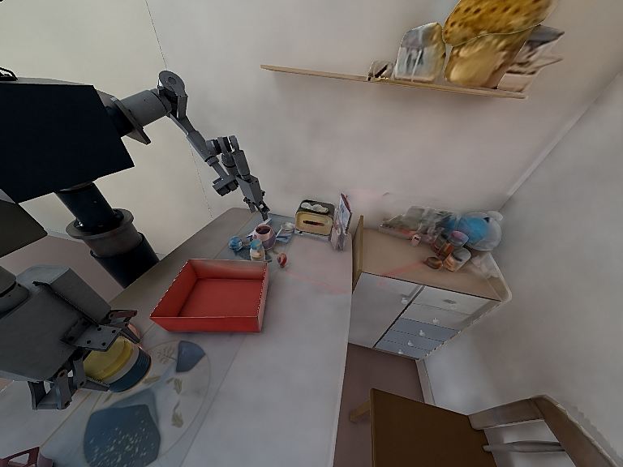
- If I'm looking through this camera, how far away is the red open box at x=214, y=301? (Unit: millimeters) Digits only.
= 637
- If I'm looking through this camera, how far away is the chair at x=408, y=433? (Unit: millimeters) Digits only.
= 632
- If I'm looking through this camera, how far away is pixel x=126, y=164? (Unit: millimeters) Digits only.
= 594
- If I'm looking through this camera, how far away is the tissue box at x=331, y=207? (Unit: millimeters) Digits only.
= 930
